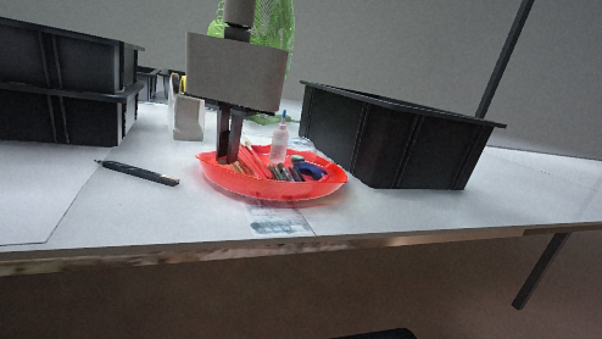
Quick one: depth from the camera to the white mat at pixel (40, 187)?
I'd estimate 0.330 m.
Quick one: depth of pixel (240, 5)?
I'd estimate 0.372 m.
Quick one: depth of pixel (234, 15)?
I'd estimate 0.375 m.
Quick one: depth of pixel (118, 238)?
I'd estimate 0.271 m.
